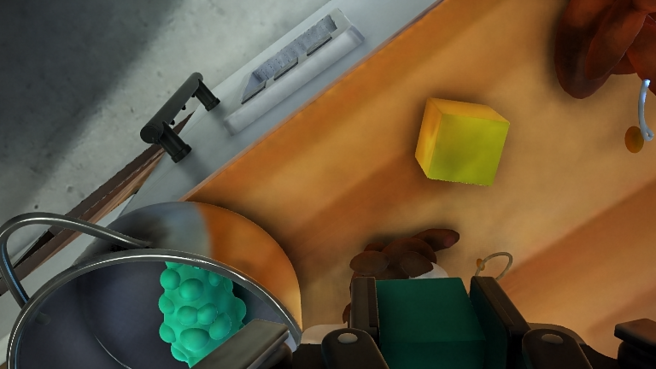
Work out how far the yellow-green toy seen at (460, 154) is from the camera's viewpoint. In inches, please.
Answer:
Approx. 8.9 inches.
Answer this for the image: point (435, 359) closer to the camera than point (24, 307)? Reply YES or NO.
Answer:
YES.
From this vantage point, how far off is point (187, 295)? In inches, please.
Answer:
Approx. 9.6 inches.
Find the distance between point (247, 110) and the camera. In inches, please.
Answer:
Approx. 14.1 inches.
